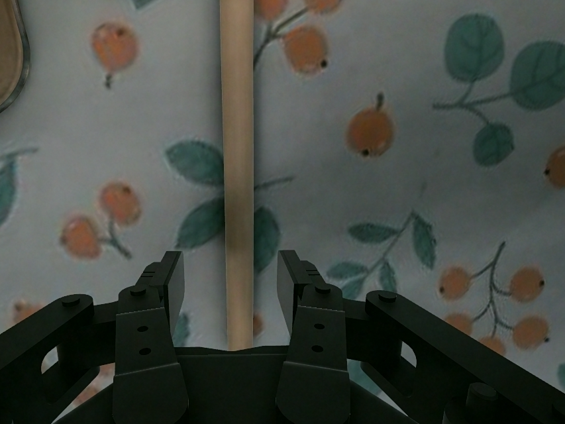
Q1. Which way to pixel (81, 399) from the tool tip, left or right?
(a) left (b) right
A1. a

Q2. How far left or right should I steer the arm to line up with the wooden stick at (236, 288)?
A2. Right 0.3 cm.

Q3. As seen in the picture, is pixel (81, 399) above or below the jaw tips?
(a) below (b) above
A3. a

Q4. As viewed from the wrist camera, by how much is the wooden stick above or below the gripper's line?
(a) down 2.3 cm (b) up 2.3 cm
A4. a

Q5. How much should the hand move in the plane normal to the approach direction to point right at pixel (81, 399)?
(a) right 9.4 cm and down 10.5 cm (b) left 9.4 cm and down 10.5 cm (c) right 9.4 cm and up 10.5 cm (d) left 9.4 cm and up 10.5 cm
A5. b

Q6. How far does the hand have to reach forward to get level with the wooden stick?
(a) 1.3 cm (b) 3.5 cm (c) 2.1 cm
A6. b

